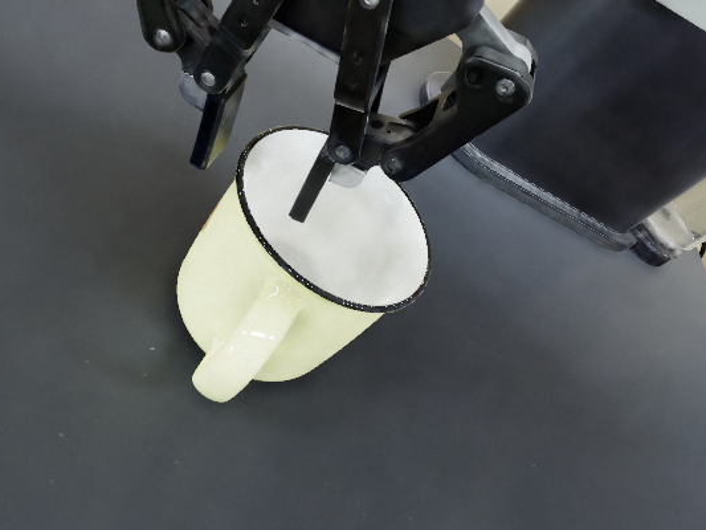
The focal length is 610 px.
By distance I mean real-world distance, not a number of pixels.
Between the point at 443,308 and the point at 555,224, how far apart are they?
21.4 centimetres

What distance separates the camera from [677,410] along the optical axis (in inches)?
19.84

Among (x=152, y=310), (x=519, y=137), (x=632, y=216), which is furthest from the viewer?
(x=632, y=216)

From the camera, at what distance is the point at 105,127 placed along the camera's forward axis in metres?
0.327

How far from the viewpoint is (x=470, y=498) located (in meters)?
0.329

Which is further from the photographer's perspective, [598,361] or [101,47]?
[598,361]

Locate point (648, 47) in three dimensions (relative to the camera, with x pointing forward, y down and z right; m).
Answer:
(0.443, -0.159, 0.215)

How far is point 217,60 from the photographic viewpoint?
8.05 inches

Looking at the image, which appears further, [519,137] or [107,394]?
[519,137]

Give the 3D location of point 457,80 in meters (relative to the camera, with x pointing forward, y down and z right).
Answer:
(0.186, -0.056, 0.032)

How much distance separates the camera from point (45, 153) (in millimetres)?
298

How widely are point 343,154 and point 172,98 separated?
194 millimetres

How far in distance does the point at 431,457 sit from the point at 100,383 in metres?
0.173

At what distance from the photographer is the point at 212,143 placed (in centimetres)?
23.4

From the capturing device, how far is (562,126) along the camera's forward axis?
49.9cm

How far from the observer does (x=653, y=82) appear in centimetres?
46.5

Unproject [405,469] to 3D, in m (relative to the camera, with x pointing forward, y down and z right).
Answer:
(0.315, 0.105, 0.027)

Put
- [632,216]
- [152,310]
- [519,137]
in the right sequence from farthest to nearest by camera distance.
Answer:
1. [632,216]
2. [519,137]
3. [152,310]

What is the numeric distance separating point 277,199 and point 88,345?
110mm

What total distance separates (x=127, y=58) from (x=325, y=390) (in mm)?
226

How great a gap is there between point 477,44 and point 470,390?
0.791ft

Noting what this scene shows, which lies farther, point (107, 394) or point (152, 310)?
point (152, 310)

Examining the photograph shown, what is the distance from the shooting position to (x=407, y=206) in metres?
0.292
